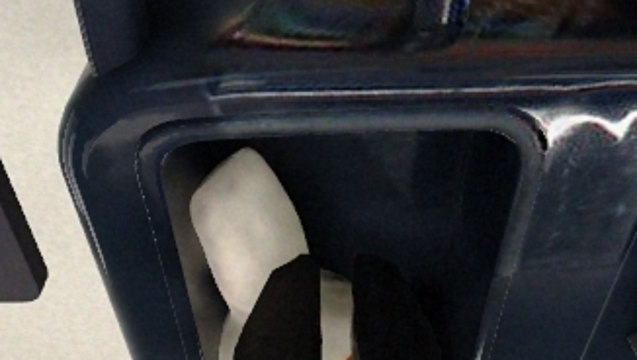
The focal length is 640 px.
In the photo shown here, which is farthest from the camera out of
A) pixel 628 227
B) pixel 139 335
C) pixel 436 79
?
pixel 139 335

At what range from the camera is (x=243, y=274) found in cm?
15.7

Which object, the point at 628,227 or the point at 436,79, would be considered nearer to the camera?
the point at 436,79

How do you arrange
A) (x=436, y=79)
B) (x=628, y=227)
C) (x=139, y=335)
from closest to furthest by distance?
(x=436, y=79)
(x=628, y=227)
(x=139, y=335)

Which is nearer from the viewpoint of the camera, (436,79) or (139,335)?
(436,79)

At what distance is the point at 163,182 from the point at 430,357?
0.064 m

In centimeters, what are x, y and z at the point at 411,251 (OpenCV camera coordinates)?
(2.7, 2.0, 18.9)

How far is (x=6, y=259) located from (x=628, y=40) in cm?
20.4

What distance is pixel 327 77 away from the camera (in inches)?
4.35

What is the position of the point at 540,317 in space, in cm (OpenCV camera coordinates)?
(5.4, 3.3, 15.9)

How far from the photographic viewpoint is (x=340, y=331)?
174 millimetres

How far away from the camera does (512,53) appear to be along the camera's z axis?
109 millimetres

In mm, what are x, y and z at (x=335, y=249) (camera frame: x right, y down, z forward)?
(5, 20, 189)

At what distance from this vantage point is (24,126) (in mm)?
1043

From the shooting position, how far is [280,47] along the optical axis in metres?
0.111

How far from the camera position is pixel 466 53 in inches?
4.29

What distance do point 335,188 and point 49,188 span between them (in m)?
1.083

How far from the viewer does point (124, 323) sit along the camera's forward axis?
0.162 m

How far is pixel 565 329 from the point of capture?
16.2 cm

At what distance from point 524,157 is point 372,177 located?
0.178 feet

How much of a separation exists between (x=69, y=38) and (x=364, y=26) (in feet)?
3.011

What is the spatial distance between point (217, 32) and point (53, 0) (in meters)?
0.880
